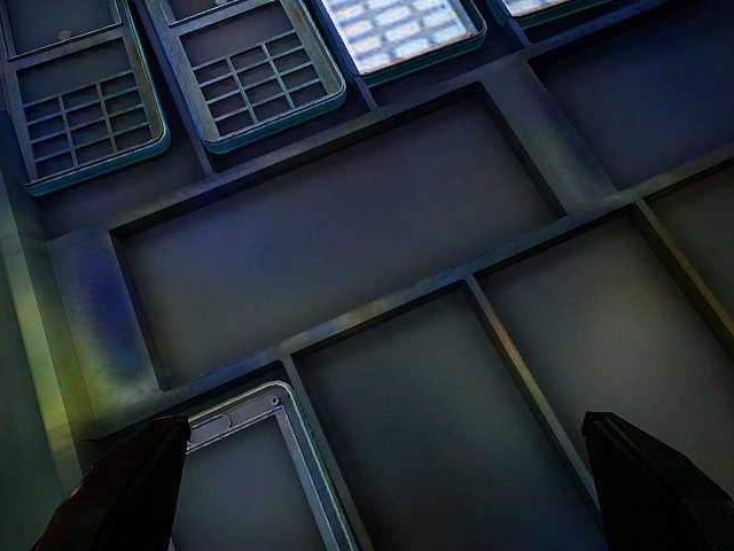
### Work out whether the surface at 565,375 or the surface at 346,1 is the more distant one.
The surface at 346,1

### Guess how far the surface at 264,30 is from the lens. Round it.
0.23 meters

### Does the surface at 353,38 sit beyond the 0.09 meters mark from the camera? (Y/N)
Y

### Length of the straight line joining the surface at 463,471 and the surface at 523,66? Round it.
0.14 meters

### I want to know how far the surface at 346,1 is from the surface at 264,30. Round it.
0.03 meters

